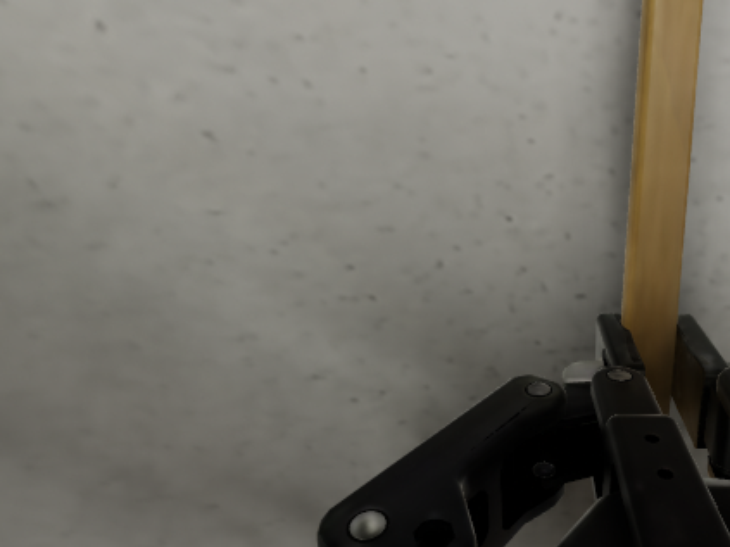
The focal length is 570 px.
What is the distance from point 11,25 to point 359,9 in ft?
0.337

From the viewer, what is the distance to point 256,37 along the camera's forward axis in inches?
6.90

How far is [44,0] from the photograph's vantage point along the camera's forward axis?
0.627ft

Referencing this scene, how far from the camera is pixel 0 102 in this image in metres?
0.205

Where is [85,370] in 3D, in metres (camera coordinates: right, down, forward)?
(-0.089, 0.035, 0.228)

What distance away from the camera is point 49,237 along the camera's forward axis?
0.215 m

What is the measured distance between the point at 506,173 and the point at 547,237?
0.023m

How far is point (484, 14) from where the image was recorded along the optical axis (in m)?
0.154

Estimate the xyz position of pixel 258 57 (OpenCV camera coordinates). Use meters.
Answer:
(-0.024, -0.061, 0.177)

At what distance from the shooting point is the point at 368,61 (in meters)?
0.167

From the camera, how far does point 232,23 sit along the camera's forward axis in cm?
17.6

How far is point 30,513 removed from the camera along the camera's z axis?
0.258 meters
